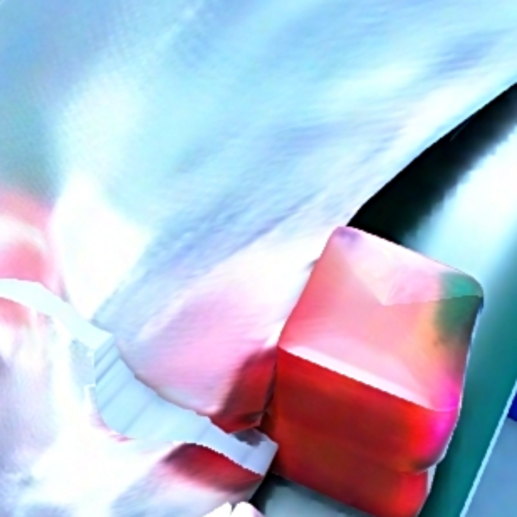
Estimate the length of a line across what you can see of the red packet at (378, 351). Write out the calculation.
Actual span ≈ 14.9 cm
Opposite edges: (322, 494), (418, 253)
Span in the image = √((418 - 322)² + (494 - 253)²) = 259 px
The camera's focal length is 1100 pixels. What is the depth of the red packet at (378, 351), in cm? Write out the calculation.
Depth = focal length · actual span / span in the image = 1100 · 14.9 / 259 = 63.3 cm
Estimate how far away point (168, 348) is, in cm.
52.1
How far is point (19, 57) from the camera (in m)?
0.637
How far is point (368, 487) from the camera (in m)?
0.597
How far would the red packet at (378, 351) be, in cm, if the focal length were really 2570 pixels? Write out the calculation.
Depth = focal length · actual span / span in the image = 2570 · 14.9 / 259 = 147.8 cm
